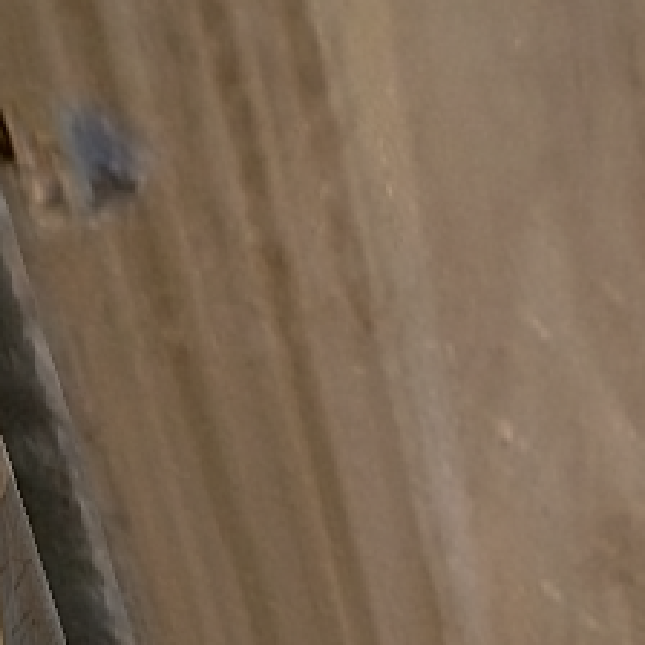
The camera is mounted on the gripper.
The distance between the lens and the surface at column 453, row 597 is 28.4 centimeters.
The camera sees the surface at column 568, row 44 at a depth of 22.9 centimeters.
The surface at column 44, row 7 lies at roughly 26.1 centimeters from the camera.
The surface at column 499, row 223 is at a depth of 24.6 centimeters.
